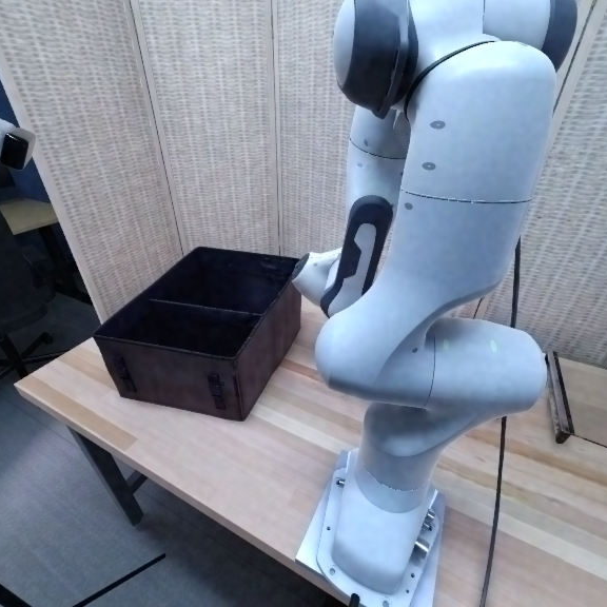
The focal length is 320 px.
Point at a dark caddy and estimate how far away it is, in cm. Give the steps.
Location: (239, 318)
Opposite edges: (109, 317), (292, 343)
Apparent size = sqrt((292 - 109)^2 + (343 - 317)^2) = 185 px
Physical size ≈ 45.4 cm
Depth = focal length * physical size / apparent size = 320 * 45.4 / 185 = 78.5 cm
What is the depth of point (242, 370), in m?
0.67
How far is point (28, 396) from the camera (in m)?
0.81
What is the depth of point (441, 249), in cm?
27.5
